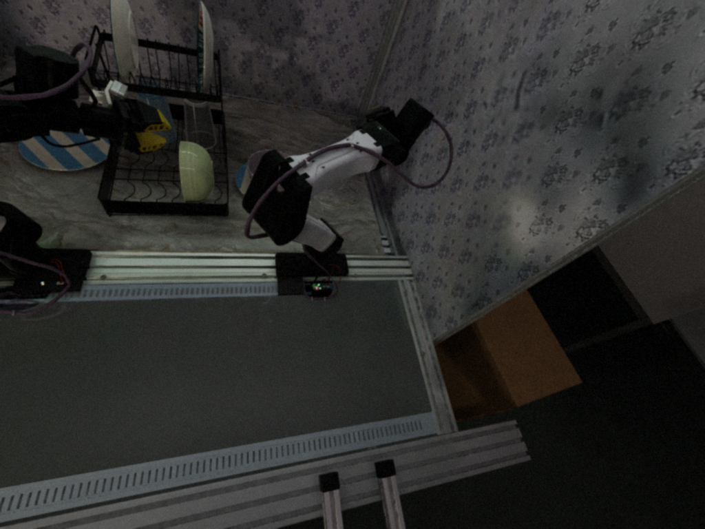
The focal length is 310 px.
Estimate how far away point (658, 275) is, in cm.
120.7
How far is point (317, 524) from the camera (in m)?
1.18
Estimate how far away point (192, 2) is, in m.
0.94
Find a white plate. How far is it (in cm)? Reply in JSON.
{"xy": [120, 8], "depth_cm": 62.5}
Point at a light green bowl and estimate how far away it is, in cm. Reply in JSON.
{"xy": [193, 189], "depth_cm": 75.0}
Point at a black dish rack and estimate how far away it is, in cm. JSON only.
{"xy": [175, 112], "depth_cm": 96.5}
